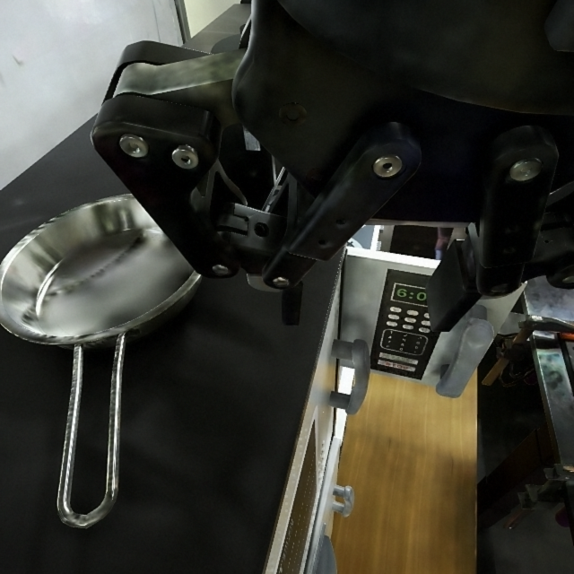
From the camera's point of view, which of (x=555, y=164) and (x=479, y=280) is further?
(x=479, y=280)

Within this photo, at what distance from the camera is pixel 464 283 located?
0.431ft

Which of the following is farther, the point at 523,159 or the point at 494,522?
the point at 494,522

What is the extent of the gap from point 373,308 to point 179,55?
25.1cm

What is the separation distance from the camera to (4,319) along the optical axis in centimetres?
20.1

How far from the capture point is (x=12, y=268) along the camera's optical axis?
0.231 m

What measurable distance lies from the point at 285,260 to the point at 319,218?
0.026 meters

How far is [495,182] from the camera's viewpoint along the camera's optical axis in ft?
0.251

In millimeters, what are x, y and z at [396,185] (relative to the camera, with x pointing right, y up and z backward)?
(22, 20, -78)

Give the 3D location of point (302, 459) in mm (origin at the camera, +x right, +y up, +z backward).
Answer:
(9, -99, -229)

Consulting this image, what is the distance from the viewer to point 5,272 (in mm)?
226

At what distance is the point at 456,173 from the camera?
0.084 m

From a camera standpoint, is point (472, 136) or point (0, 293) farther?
point (0, 293)

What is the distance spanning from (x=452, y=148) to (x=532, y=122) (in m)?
0.014

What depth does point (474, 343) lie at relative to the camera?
0.267 metres

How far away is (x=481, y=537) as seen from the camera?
1.113 metres
